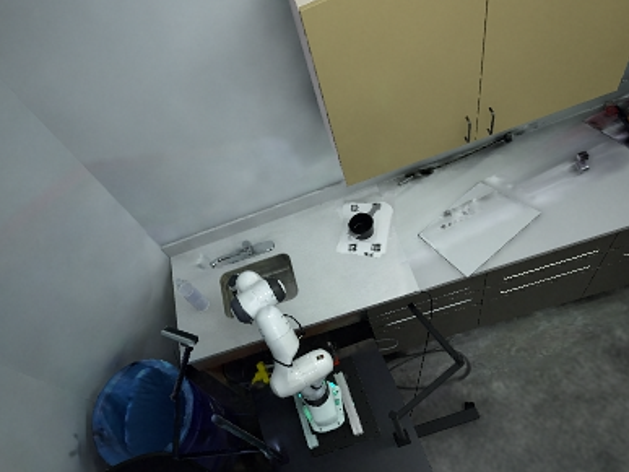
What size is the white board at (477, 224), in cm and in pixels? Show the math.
Real size: about 41.2 cm
Opposite edges: (442, 257), (510, 196)
Size in pixels = sqrt((510 - 442)^2 + (257 - 196)^2) = 91 px
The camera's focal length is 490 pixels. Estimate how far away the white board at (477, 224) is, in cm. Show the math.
Depth = focal length * real size / size in pixels = 490 * 41.2 / 91 = 221.8 cm
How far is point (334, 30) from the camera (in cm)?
133.8
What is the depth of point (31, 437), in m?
2.119
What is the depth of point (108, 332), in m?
2.525
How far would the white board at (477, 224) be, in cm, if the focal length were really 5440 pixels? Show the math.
Depth = focal length * real size / size in pixels = 5440 * 41.2 / 91 = 2462.9 cm
